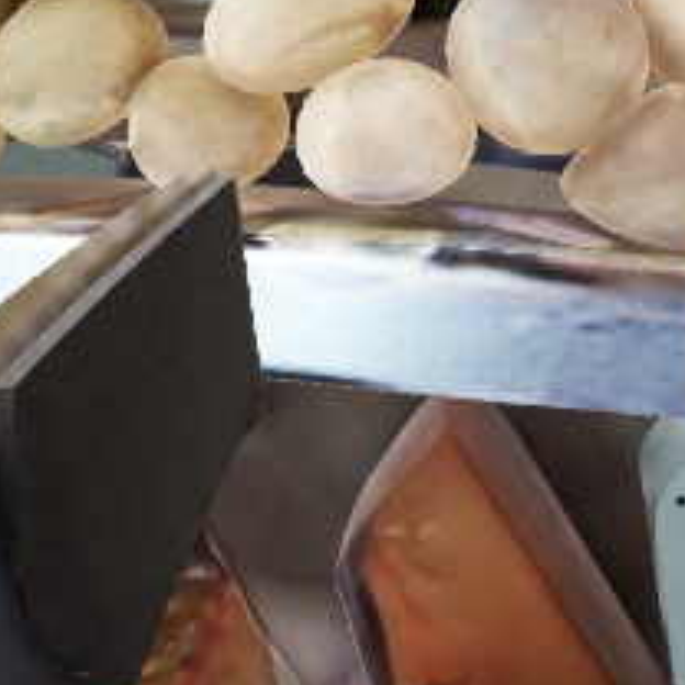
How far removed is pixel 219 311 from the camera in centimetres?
8.6

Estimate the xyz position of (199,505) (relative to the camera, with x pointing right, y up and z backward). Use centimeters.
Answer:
(-1.5, -1.6, -7.8)

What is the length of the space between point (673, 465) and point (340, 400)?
1.795 ft

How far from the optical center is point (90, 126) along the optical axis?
0.605 feet

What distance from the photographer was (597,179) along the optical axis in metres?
0.147

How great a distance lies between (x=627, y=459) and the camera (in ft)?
3.603

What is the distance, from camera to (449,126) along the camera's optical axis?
0.157 m

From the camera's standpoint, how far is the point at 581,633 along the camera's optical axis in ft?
2.697

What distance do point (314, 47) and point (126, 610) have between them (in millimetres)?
124

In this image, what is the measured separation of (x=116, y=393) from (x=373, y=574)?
2.832 feet

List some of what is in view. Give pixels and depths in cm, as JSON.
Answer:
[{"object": "beige potato", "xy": [584, 70], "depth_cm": 13.8}]

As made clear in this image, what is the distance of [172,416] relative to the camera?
0.073 metres

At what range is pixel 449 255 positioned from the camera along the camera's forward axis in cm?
14.3

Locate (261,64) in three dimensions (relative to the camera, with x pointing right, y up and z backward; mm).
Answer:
(-18, 56, -156)
